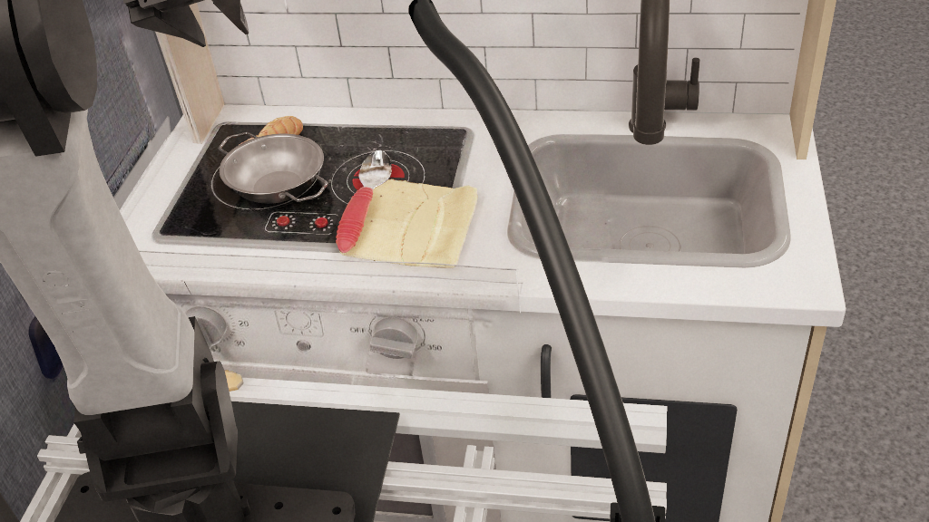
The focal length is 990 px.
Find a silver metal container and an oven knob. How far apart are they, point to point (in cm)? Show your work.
Silver metal container: pixel (262, 158), depth ~ 97.8 cm
Oven knob: pixel (399, 332), depth ~ 86.8 cm
Gap across the image ~ 21.8 cm
Depth gap = 97.8 - 86.8 = 11.0 cm
Distance = sqrt(gap across the image**2 + depth gap**2) = sqrt(21.8**2 + 11.0**2) = 24.4 cm
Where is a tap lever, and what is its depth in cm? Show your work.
Pixel: (693, 86)
Opposite edges: (692, 110), (695, 57)
Span in pixels = sqrt((695 - 692)**2 + (110 - 57)**2) = 53 px
Actual span ~ 5.2 cm
Depth = focal length * actual span / span in pixels = 990 * 5.2 / 53 = 97.1 cm
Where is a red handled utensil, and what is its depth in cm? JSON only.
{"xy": [351, 221], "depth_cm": 88.1}
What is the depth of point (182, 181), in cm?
97.7
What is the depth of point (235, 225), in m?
0.92
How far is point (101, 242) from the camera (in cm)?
46.4
